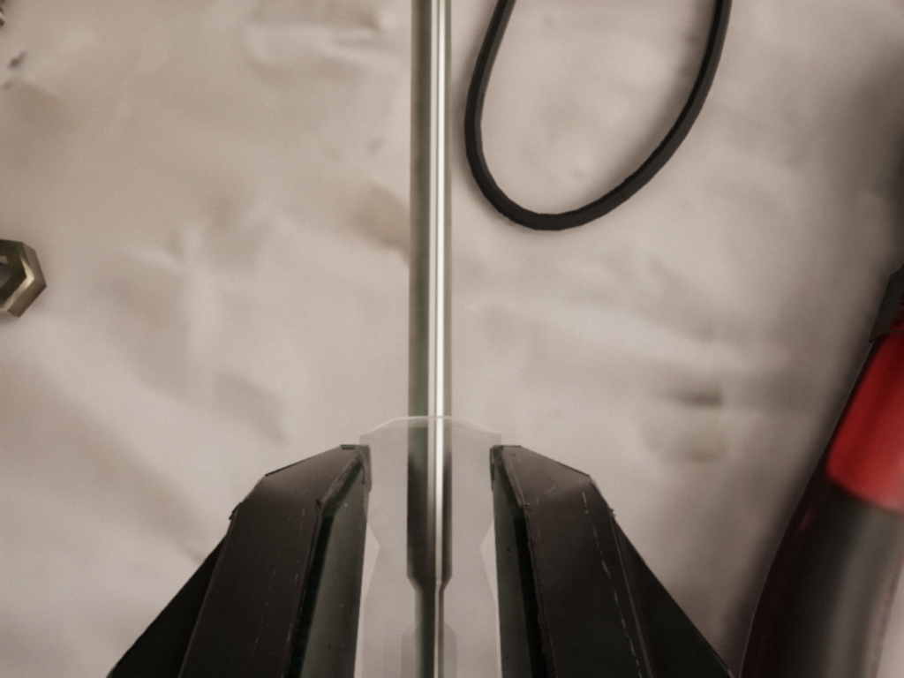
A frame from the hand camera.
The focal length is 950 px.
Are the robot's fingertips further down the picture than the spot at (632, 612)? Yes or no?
No.
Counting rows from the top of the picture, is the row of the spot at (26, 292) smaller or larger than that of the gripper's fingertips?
The row number is smaller for the spot at (26, 292).
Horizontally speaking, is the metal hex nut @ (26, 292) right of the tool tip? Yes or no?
no
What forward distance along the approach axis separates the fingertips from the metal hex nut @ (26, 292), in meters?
Around 0.066 meters forward.
